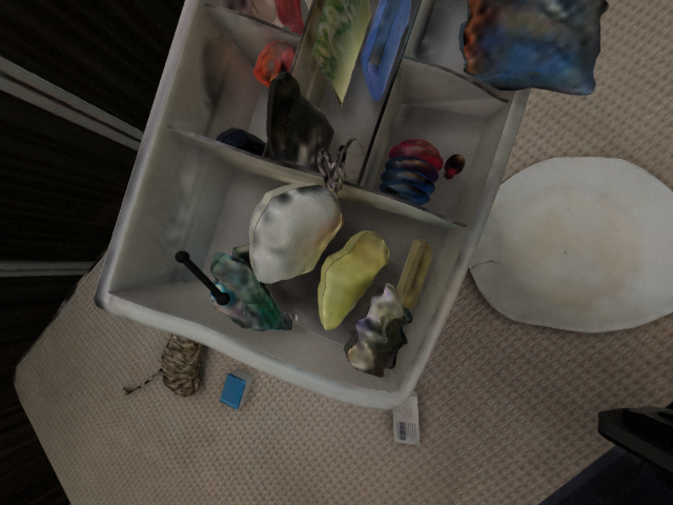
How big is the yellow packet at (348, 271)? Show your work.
True size ≈ 4.2 cm
Edge pixels: (318, 309), (378, 234)
Apparent size = sqrt((378 - 318)^2 + (309 - 234)^2) = 96 px
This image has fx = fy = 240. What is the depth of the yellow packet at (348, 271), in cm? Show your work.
Depth = focal length * true size / apparent size = 240 * 4.2 / 96 = 10.5 cm
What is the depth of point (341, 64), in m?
0.119
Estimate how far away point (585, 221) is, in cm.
26.5
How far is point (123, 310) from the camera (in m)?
0.107
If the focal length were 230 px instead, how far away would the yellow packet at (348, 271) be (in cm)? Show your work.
Depth = focal length * true size / apparent size = 230 * 4.2 / 96 = 10.1 cm
